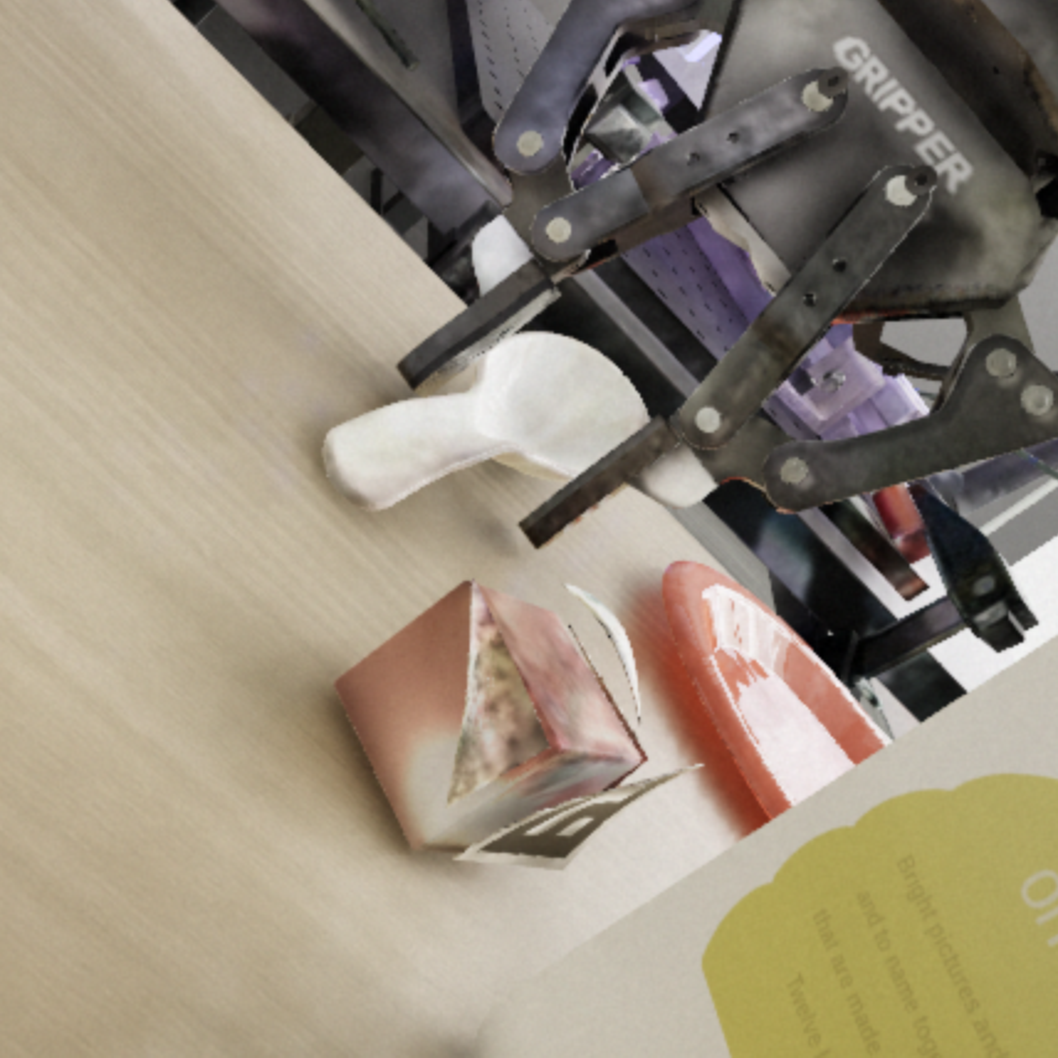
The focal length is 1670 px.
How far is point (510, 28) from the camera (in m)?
0.91
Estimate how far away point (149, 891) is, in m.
0.18
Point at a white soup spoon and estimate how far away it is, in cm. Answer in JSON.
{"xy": [547, 396], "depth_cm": 41.5}
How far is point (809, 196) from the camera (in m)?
0.34
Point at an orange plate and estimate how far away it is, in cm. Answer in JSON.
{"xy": [782, 688], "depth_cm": 44.4}
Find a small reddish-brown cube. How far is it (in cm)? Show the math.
Position in the image: (438, 695)
Edge pixels: (413, 620), (586, 845)
Apparent span = √((586 - 413)² + (845 - 620)²) = 284 px
Actual span ≈ 4.3 cm
Depth = focal length · actual span / apparent span = 1670 · 4.3 / 284 = 25.3 cm
